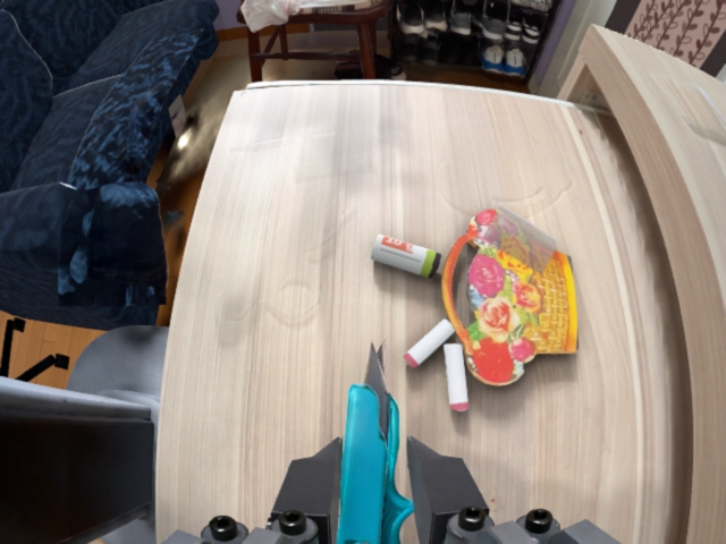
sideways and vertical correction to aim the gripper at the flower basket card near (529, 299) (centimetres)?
9.6 cm right; 4.6 cm up

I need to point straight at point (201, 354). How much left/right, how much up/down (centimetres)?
10.1 cm left; 1.3 cm up

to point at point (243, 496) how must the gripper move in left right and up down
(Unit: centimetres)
7.1 cm left; 6.4 cm down

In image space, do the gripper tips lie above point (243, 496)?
Yes

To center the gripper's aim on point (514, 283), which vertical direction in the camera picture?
Up

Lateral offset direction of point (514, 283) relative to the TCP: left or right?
Right

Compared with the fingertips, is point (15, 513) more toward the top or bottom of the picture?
Bottom

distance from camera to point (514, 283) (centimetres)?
Roughly 20.6 cm

